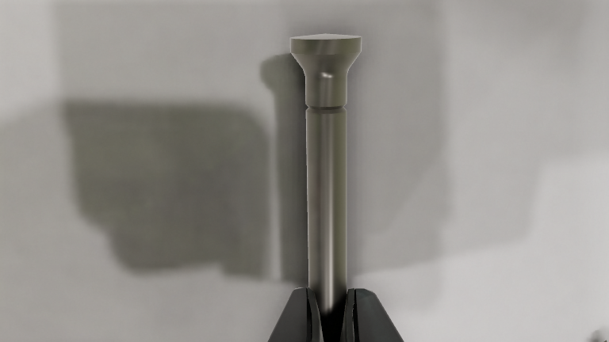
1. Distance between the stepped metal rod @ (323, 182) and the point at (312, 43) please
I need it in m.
That's roughly 0.020 m.
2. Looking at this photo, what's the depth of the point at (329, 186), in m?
Roughly 0.091 m.
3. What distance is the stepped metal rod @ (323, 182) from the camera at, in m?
0.090 m from the camera.
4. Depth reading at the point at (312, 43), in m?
The camera is 0.083 m from the point at (312, 43).
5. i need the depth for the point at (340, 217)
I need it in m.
Somewhere near 0.093 m.
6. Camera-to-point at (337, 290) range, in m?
The camera is 0.095 m from the point at (337, 290).
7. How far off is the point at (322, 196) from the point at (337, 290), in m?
I'd say 0.016 m.
